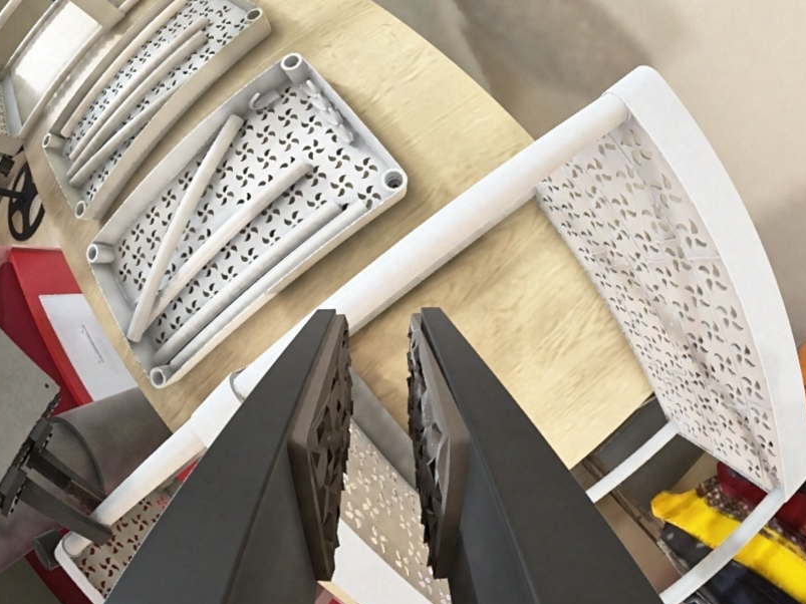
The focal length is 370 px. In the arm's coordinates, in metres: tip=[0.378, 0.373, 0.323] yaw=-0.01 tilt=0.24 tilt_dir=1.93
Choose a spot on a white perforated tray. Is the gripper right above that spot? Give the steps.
White perforated tray: pixel (112, 235)
Spot straight below the gripper: (405, 311)
Offset right in the image ≈ -0.344 m
Offset up in the image ≈ 0.099 m
Image right, in the arm's axes = (cos(yaw), sin(yaw)) = (cos(-0.01), sin(-0.01)) = (1.000, -0.010)
Image up, in the arm's axes = (-sin(yaw), cos(yaw)) = (0.010, 1.000)
Move = offset right · image right + offset up · image up = -0.344 · (1.000, -0.010) + 0.099 · (0.010, 1.000) = (-0.343, 0.102) m
Target = tip + move = (0.378, 0.373) + (-0.343, 0.102) = (0.035, 0.475) m
Distance to move = √((-0.343)² + 0.102²) = 0.358 m
Lined up (within 0.02 m)? 0.358 ≥ 0.02, so no
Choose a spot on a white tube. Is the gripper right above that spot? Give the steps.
White tube: pixel (232, 290)
Spot straight below the gripper: (405, 311)
Offset right in the image ≈ -0.167 m
Offset up in the image ≈ 0.023 m
Image right, in the arm's axes = (cos(yaw), sin(yaw)) = (cos(-0.01), sin(-0.01)) = (1.000, -0.010)
Image up, in the arm's axes = (-sin(yaw), cos(yaw)) = (0.010, 1.000)
Move = offset right · image right + offset up · image up = -0.167 · (1.000, -0.010) + 0.023 · (0.010, 1.000) = (-0.167, 0.025) m
Target = tip + move = (0.378, 0.373) + (-0.167, 0.025) = (0.211, 0.398) m
Distance to move = √((-0.167)² + 0.025²) = 0.169 m
Lined up (within 0.02 m)? 0.169 ≥ 0.02, so no
